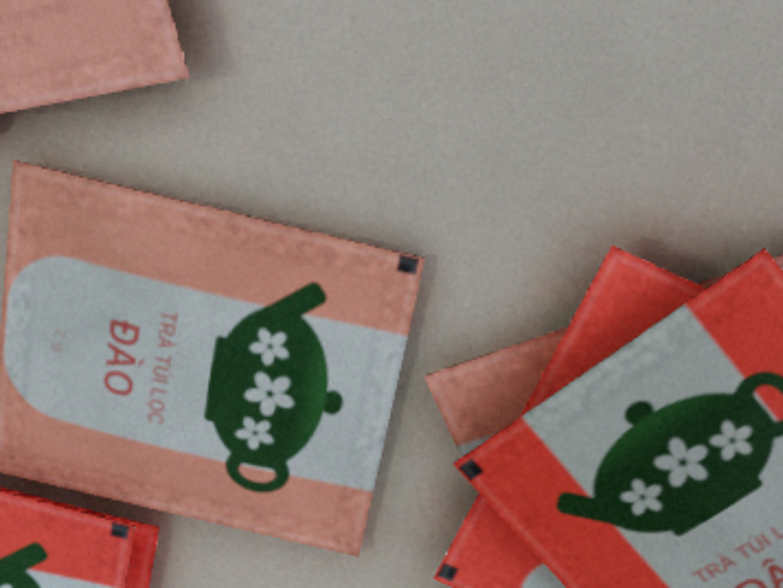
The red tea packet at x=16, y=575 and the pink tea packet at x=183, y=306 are 6.8cm apart.
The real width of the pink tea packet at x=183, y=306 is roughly 7.5cm.
